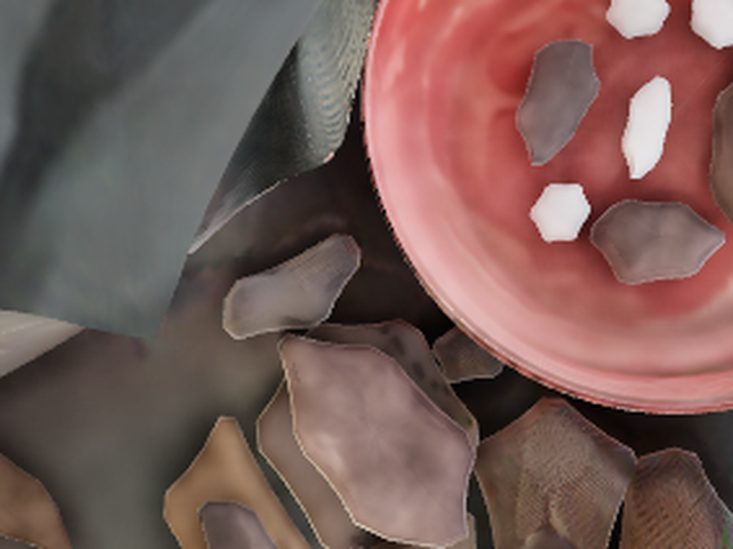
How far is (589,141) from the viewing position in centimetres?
47.3

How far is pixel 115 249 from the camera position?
0.275 m

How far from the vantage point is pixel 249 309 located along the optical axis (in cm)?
45.8

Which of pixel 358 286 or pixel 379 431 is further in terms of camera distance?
pixel 358 286

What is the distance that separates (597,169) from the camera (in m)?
0.472

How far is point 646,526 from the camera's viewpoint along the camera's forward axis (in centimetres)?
44.9

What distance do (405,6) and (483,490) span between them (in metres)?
0.115

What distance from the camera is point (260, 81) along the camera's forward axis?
0.948ft

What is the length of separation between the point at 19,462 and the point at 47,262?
0.204 meters

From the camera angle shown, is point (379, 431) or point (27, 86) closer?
point (27, 86)

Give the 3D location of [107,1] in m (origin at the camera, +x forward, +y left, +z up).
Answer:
(0.275, 0.036, 0.038)

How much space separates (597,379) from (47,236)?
19.5 cm

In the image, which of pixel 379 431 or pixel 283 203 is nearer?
pixel 379 431

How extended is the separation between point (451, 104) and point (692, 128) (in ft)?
0.196

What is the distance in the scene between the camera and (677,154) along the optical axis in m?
0.472

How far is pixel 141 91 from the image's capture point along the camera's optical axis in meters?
0.278

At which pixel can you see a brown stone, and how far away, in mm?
(527,488), 451 mm

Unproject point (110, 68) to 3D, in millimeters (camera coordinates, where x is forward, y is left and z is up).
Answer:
(277, 36, 29)
